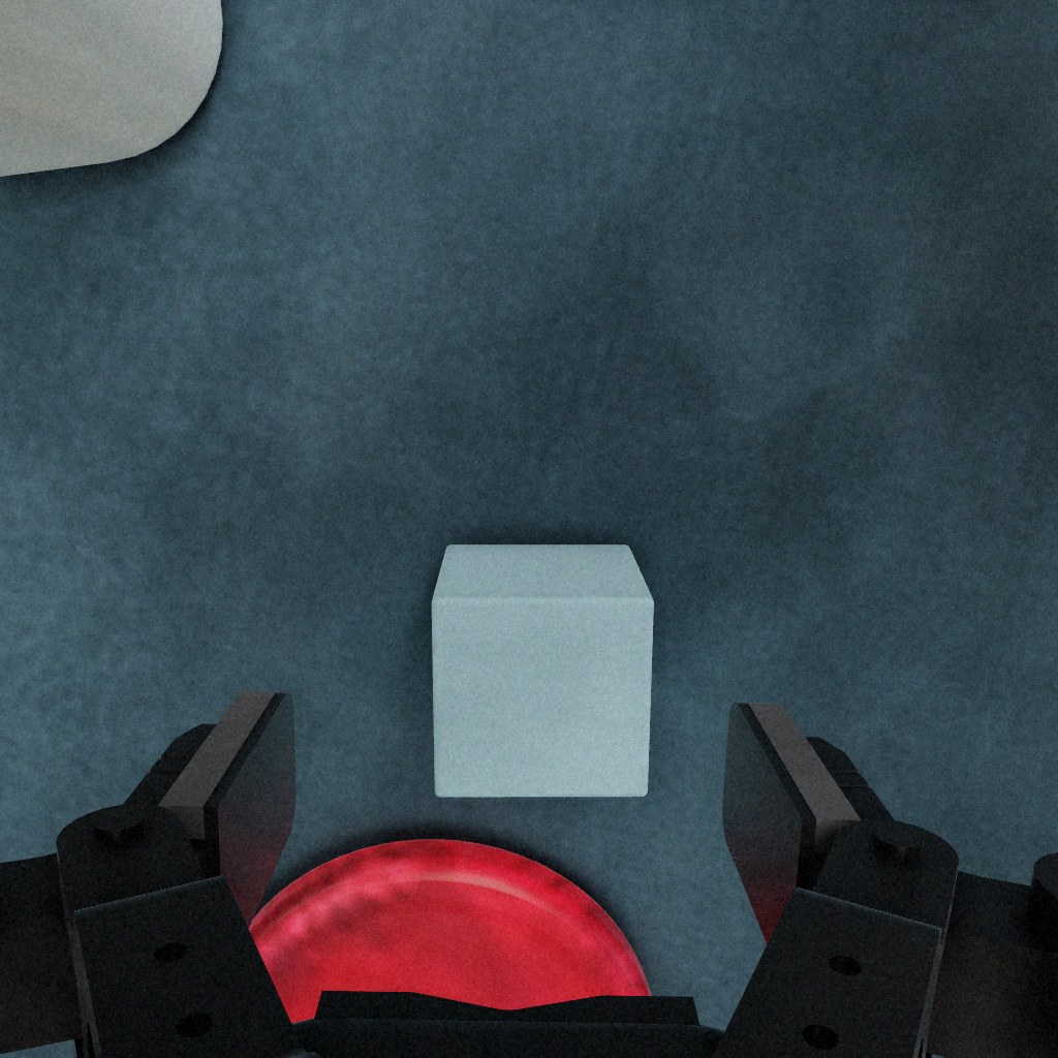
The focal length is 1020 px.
Determine whether the pale blue-grey cube is wider than 2 cm.
Answer: Yep.
Guess how far the pale blue-grey cube is from the lens. Report lengths in centimeters.
Answer: Roughly 17.0 cm.
